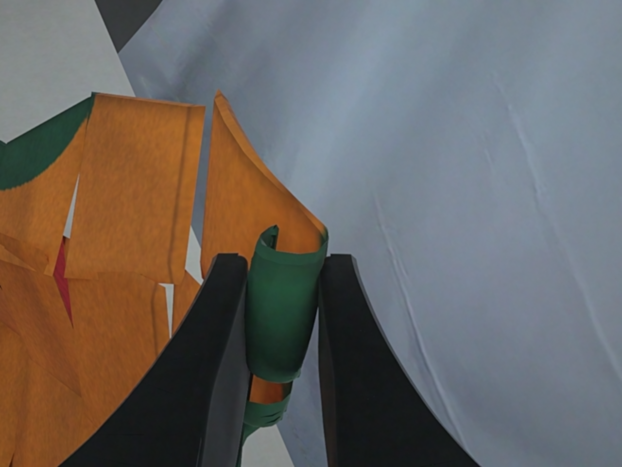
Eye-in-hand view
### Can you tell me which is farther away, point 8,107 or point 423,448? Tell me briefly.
point 8,107

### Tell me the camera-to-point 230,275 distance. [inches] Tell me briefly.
Depth: 5.2 inches.

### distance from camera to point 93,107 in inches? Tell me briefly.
I'd estimate 11.1 inches.

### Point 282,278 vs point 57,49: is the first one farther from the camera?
no

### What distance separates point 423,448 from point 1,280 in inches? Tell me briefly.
It comes to 12.0 inches.

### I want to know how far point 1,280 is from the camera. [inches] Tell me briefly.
Depth: 13.8 inches.

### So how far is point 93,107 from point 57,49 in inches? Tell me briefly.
About 24.4 inches.

